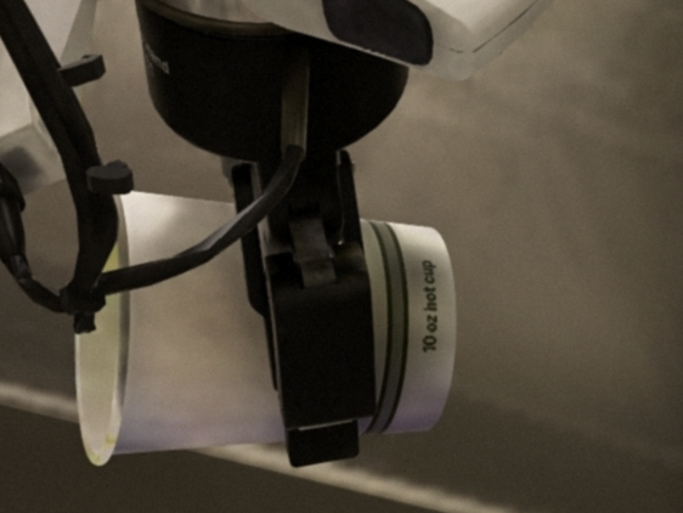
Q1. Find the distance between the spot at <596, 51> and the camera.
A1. Its depth is about 82.3cm.

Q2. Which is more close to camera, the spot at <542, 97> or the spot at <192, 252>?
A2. The spot at <192, 252>, I think.

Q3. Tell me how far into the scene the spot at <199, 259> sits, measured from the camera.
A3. Roughly 57.3cm.

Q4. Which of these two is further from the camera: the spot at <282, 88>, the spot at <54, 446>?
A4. The spot at <54, 446>.

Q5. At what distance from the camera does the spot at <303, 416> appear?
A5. Roughly 69.4cm from the viewpoint.

